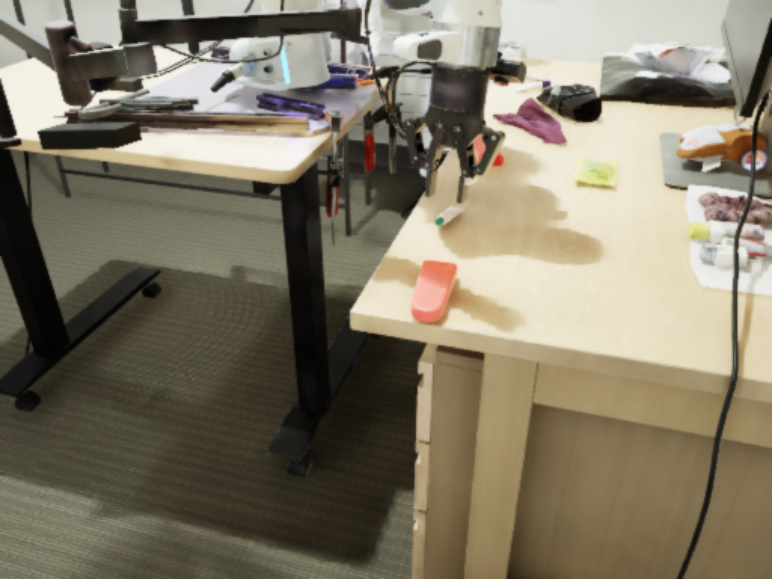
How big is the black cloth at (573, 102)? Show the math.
Real span ≈ 12.3 cm
Opposite edges: (541, 102), (601, 102)
Span in the image = 601 - 541 = 60 px
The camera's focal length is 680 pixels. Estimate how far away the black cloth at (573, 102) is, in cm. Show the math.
Depth = focal length · real span / span in the image = 680 · 12.3 / 60 = 139.4 cm
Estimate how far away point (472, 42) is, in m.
0.821
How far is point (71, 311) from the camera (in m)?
2.127
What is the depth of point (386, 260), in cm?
86.0
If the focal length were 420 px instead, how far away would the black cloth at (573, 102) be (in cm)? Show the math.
Depth = focal length · real span / span in the image = 420 · 12.3 / 60 = 86.1 cm
